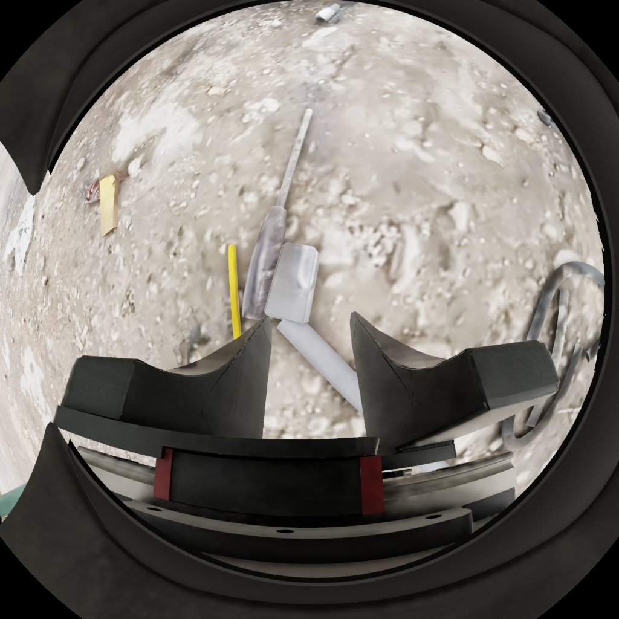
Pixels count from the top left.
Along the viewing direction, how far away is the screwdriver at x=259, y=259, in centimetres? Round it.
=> 24 cm
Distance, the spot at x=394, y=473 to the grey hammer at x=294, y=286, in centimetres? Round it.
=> 19 cm
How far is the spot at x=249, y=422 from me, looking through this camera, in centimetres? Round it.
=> 10 cm
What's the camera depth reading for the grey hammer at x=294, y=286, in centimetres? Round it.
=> 23 cm
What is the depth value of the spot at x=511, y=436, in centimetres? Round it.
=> 20 cm
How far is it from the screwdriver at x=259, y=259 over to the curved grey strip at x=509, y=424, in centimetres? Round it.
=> 30 cm
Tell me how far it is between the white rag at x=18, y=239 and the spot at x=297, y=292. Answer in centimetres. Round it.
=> 90 cm
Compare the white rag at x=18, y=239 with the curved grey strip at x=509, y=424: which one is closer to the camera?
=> The curved grey strip
